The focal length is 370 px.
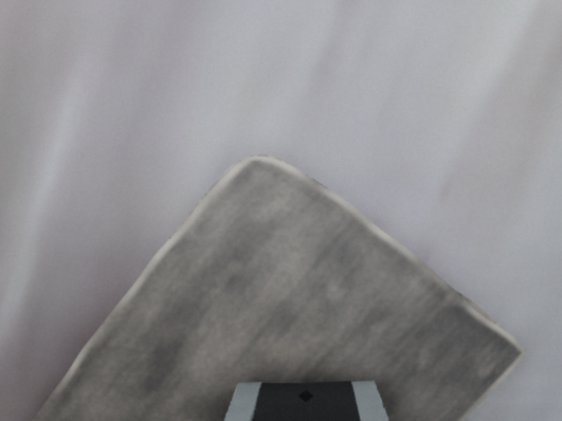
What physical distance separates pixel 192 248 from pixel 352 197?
35mm

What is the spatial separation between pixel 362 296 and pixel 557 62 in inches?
2.38

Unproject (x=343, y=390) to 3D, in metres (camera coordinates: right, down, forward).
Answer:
(0.012, 0.036, 0.074)

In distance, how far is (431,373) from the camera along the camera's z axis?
81 millimetres

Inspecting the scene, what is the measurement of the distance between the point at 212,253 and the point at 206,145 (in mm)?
22

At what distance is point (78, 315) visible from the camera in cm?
8.3

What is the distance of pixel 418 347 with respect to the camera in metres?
0.080

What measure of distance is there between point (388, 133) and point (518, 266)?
40mm

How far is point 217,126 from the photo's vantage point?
7.5 centimetres

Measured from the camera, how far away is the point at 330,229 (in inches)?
3.01

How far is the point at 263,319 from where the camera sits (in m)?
0.080

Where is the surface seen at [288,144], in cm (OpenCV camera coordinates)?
(0.2, -1.3, 7.5)

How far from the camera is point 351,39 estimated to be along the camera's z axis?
7.2 centimetres

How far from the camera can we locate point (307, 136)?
75 millimetres

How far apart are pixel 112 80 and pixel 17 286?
4.8 cm

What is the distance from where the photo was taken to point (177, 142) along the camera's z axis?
3.00 inches

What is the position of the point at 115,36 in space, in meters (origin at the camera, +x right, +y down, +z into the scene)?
(-0.031, -0.033, 0.073)
